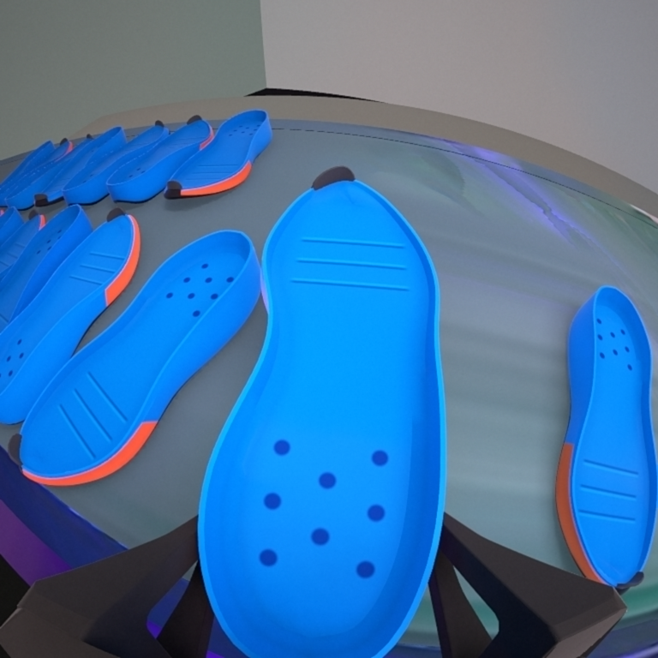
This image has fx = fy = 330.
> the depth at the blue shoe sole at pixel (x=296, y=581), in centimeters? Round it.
8 cm, roughly.
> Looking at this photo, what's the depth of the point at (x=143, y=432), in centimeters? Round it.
18 cm.
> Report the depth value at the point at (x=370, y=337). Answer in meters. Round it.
Roughly 0.14 m.
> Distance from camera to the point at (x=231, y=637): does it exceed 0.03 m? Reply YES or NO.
YES.
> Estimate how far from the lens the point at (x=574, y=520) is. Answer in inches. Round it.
That's 5 in.
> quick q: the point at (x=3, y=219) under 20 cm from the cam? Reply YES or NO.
NO.
